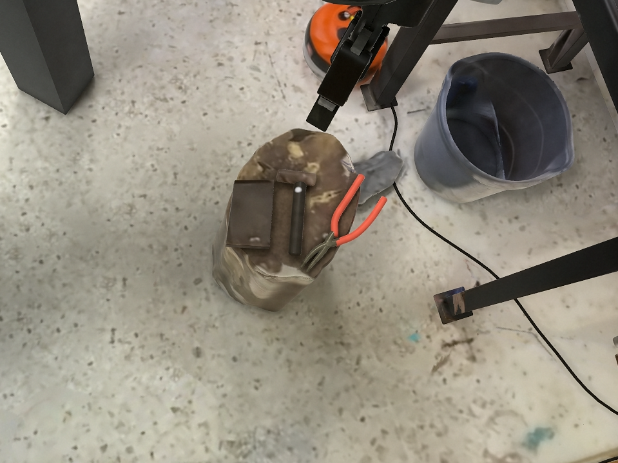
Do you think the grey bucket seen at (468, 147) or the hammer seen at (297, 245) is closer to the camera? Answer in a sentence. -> It's the hammer.
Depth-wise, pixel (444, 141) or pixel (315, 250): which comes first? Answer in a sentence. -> That's pixel (315, 250).
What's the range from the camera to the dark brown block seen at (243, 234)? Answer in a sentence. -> The dark brown block seen at (243, 234) sits about 100.8 cm away.
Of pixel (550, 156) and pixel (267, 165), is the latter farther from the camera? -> No.
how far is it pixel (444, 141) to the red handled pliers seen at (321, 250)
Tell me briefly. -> Straight line: 42.8 cm.
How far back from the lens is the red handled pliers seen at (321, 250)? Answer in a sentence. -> It's about 103.8 cm away.
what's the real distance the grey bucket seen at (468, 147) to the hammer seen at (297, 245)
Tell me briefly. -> About 74.3 cm, straight-line.
